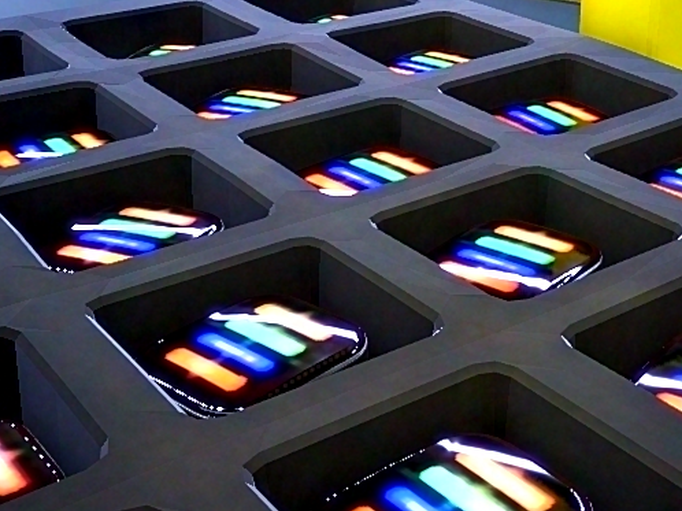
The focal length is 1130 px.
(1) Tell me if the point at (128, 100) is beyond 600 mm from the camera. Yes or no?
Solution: No
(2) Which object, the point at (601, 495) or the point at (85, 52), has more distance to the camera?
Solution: The point at (85, 52)
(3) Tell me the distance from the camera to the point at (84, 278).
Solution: 278 mm
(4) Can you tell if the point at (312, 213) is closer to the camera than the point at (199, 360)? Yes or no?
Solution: No
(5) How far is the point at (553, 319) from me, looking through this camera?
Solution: 247 mm
